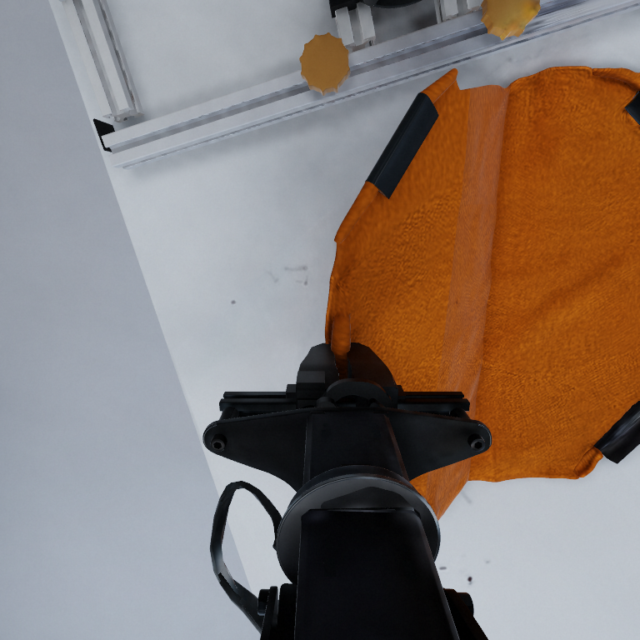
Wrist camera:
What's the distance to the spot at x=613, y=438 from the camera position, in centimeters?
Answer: Around 29.5 centimeters
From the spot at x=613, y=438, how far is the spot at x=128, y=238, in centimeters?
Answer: Around 109.8 centimeters
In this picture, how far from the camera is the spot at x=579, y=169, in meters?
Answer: Around 0.250 meters
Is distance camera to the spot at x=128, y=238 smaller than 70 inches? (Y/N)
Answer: Y
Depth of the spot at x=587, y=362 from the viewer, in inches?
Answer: Around 11.2 inches
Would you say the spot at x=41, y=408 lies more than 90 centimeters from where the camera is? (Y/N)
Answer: Y
